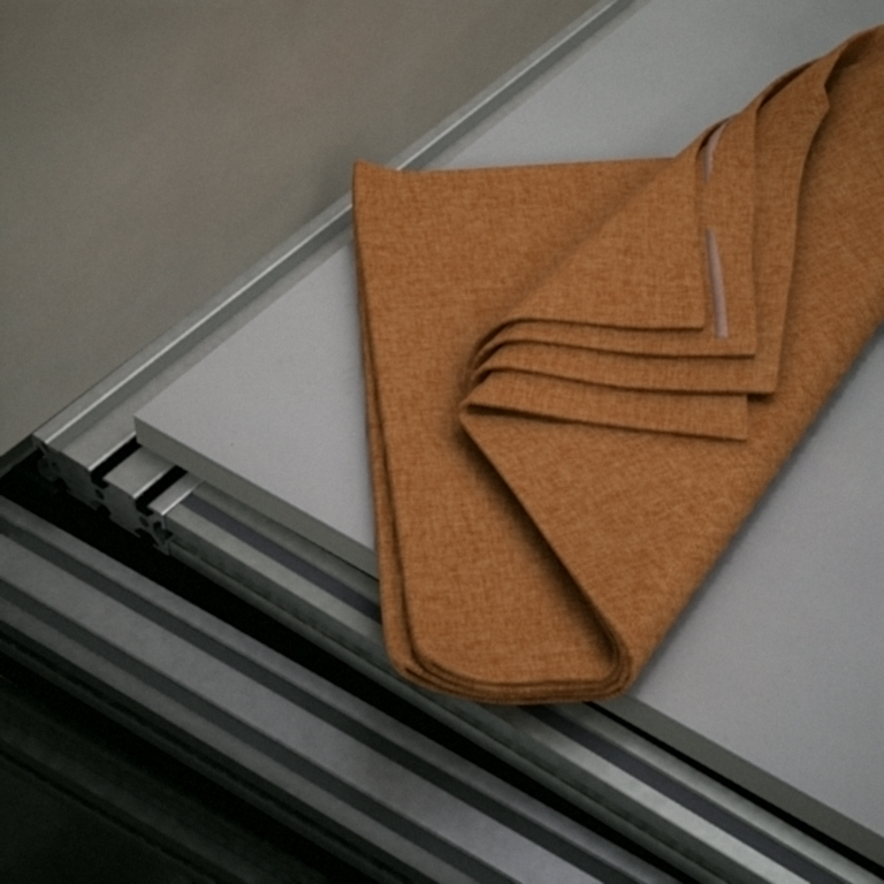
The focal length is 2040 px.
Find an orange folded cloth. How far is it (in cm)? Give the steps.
Position in the image: (492, 327)
Edges: (365, 390), (859, 353)
Apparent size = √((859 − 365)² + (390 − 353)²) = 495 px
Actual size ≈ 24.0 cm
Distance = focal length × actual size ÷ apparent size = 2040 × 24.0 ÷ 495 = 98.9 cm
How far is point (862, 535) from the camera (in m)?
0.933
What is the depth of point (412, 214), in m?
1.080
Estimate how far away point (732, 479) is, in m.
0.923
